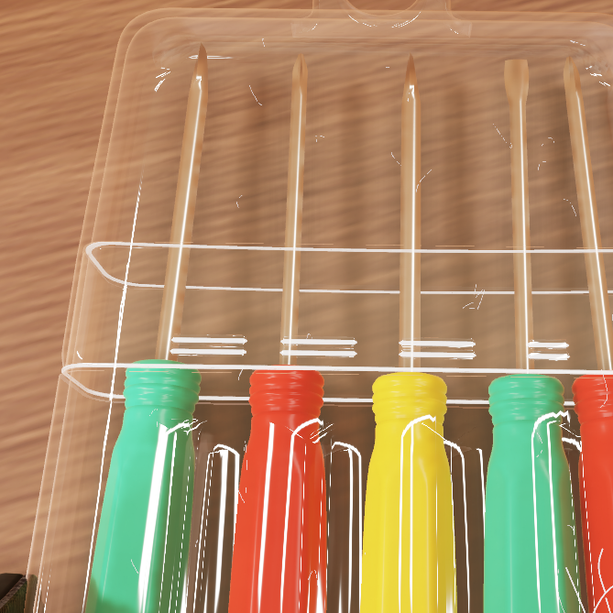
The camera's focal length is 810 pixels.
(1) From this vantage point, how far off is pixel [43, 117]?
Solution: 130 mm
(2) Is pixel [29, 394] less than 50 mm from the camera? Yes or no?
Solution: no
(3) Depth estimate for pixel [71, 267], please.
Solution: 121 mm
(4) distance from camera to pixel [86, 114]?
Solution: 130 mm
